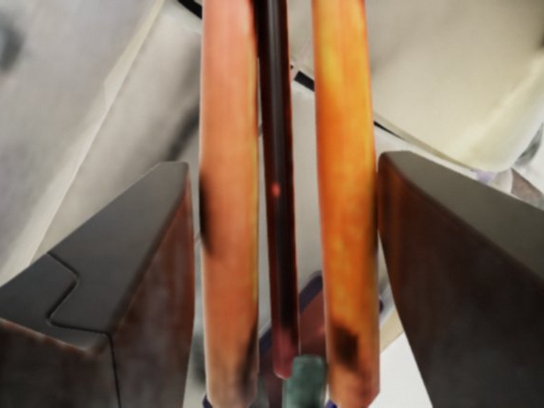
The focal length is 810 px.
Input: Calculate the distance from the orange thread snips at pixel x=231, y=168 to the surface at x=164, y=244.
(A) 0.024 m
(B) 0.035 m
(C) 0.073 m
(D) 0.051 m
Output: A
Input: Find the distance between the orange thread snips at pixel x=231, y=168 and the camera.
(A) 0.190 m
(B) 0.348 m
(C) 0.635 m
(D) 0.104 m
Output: D
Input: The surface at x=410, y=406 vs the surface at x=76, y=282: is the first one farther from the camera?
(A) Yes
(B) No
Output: A
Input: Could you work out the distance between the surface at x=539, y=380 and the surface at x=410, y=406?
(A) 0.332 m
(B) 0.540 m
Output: A
